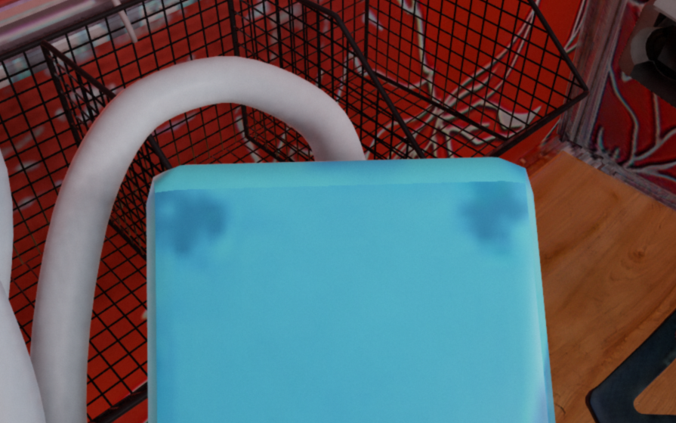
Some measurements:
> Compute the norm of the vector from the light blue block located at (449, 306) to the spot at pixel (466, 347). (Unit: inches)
0.2 in
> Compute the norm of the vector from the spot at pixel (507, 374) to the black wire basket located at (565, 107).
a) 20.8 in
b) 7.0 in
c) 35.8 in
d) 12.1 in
d
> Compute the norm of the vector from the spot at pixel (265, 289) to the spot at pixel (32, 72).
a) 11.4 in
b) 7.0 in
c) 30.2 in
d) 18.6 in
a
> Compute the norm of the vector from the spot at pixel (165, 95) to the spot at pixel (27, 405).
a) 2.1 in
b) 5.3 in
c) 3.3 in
a
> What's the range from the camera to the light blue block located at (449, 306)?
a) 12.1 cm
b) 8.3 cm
b
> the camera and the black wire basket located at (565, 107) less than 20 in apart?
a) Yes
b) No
a
